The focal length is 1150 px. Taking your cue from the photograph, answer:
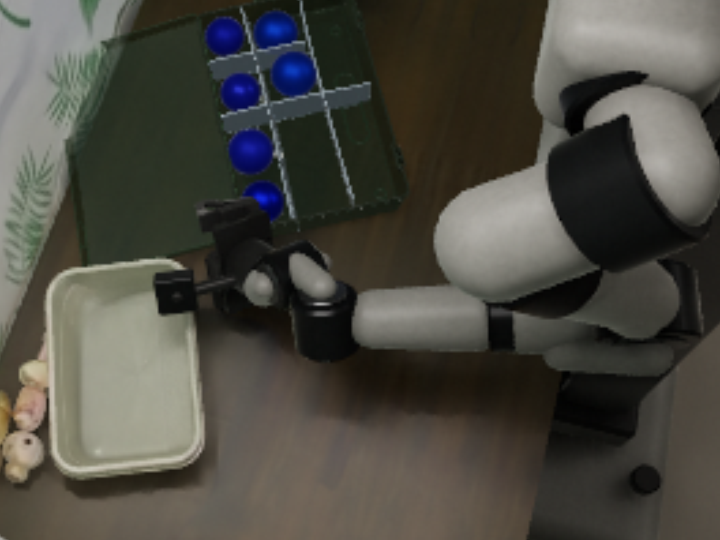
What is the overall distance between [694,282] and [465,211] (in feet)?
1.002

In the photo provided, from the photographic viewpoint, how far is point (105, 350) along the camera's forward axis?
1297 millimetres

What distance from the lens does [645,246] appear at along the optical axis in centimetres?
75.9

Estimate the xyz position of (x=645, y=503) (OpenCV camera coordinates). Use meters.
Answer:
(0.404, 0.330, 1.804)

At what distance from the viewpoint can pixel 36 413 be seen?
124.5 cm

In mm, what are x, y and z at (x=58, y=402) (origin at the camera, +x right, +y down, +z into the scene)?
(-322, 141, 1218)

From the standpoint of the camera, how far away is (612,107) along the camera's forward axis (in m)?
0.769

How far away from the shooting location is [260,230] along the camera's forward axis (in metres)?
1.220

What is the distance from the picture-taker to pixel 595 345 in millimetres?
1052

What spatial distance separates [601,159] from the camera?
29.50 inches

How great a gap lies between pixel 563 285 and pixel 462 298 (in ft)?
0.811

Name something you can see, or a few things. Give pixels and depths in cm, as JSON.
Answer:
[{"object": "white plastic bin", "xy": [91, 328], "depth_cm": 130.4}]

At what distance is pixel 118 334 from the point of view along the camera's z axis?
130.3 centimetres
